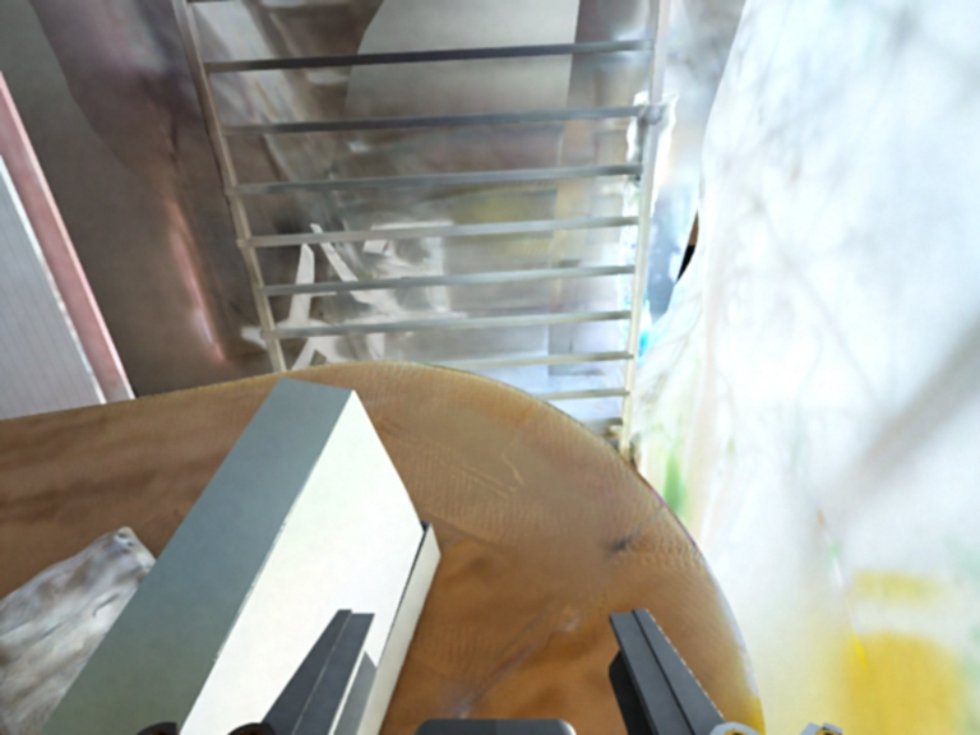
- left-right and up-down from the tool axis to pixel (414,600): left: 8 centimetres; down: 17 centimetres
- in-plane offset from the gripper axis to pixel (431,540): left: 6 centimetres; down: 12 centimetres
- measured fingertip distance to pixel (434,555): 44 centimetres
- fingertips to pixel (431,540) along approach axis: 39 centimetres
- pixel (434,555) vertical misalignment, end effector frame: down: 15 centimetres
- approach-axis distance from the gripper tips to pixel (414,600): 35 centimetres
